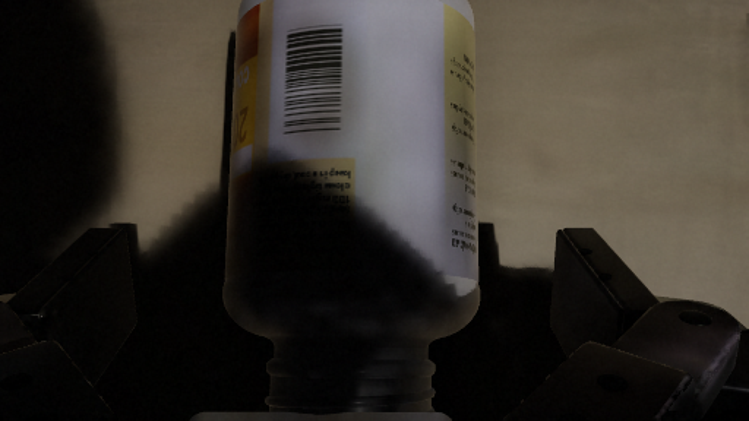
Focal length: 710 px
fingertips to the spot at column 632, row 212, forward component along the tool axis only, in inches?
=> Approximately 1.3 in
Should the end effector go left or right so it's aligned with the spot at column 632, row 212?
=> Right
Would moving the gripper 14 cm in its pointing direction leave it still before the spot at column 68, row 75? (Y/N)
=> N
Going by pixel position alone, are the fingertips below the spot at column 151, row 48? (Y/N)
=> Y
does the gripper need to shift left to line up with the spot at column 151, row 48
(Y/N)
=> Y
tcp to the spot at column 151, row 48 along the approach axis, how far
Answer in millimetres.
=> Approximately 59 mm
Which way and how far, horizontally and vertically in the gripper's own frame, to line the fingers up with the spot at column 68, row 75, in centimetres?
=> 7.9 cm left and 3.0 cm up
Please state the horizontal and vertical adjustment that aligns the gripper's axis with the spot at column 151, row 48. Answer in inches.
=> 2.2 in left and 1.5 in up
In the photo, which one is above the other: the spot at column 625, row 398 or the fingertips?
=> The fingertips
